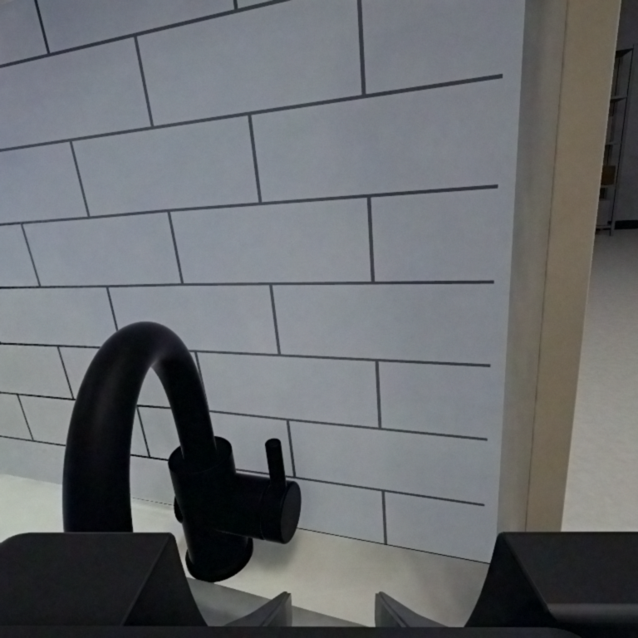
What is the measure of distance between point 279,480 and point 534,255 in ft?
0.50

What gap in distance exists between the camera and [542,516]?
0.12 m

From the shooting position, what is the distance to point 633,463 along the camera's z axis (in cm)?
125.9

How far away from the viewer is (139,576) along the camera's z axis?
0.137 feet

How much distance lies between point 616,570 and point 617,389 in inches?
78.08

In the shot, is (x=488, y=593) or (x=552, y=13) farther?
(x=552, y=13)

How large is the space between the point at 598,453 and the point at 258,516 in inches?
57.17

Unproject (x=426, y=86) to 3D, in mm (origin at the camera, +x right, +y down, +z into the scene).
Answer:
(40, -86, 159)

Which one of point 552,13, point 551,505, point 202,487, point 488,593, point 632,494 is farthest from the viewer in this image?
point 632,494

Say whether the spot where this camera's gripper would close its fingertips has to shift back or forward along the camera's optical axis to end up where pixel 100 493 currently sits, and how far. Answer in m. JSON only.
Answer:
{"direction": "back", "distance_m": 0.027}

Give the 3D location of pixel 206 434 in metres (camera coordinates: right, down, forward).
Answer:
(-0.055, 0.057, 0.210)

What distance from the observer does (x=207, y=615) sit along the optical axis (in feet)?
0.68

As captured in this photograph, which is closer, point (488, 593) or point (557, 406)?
point (488, 593)

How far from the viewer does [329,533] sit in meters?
0.25

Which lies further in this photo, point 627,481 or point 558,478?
point 627,481

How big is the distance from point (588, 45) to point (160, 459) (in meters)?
0.28

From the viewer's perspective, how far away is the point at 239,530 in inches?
8.19

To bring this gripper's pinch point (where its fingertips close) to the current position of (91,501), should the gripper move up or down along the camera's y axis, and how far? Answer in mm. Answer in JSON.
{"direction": "up", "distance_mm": 45}

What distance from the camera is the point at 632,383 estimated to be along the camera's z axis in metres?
1.69

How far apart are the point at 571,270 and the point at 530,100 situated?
62 mm

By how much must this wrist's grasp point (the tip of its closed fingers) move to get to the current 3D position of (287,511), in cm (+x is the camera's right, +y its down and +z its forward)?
(-2.0, 0.0, 6.8)

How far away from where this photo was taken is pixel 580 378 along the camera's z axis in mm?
1763

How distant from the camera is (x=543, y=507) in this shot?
11.7cm

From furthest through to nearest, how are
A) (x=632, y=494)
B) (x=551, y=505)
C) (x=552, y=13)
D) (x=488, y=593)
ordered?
(x=632, y=494), (x=551, y=505), (x=552, y=13), (x=488, y=593)

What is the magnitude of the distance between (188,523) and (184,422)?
2.18 inches

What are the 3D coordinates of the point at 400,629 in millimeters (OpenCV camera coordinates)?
(7, 25, 35)

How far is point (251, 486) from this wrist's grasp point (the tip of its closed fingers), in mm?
83
